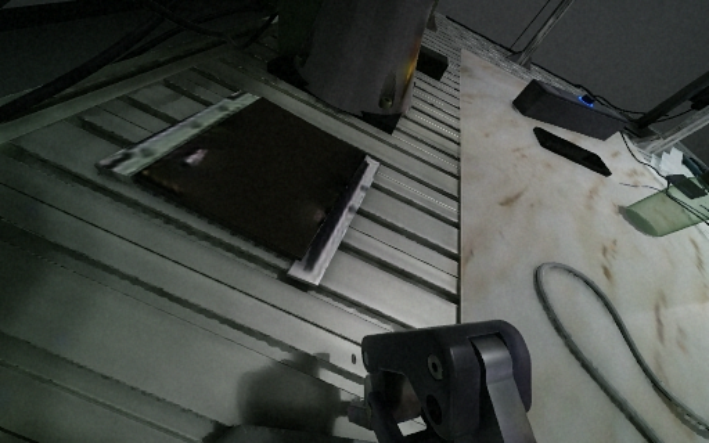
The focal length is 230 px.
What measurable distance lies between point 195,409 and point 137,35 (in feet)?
0.888

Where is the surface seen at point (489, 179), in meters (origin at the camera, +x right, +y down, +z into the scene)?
(0.196, -0.061, 0.331)

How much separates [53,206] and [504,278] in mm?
369

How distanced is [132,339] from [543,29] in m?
1.256

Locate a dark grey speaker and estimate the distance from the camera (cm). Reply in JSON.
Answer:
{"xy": [560, 111], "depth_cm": 53.3}

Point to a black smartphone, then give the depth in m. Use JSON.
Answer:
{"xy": [571, 152], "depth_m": 0.468}

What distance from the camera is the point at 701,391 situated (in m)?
0.229

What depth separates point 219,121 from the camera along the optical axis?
0.731ft

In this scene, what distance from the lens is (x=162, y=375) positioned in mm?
123

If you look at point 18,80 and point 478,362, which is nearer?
point 478,362

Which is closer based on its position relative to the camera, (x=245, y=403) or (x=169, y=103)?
(x=245, y=403)

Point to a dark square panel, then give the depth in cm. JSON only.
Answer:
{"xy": [327, 179], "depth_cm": 22.2}

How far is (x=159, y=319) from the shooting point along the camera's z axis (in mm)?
135

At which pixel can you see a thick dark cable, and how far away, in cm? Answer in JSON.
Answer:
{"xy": [49, 87], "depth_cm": 16.1}

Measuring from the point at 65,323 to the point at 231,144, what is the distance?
159 mm

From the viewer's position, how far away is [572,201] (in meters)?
0.372

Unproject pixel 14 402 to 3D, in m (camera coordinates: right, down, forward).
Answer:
(-0.155, 0.082, 0.104)

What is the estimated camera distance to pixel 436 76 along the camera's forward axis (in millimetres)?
498

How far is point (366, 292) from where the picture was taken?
0.183 metres

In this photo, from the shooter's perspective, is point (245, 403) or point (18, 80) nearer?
point (245, 403)

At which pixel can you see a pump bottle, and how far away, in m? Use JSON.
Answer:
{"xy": [677, 201], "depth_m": 0.351}

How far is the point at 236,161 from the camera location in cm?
20.0
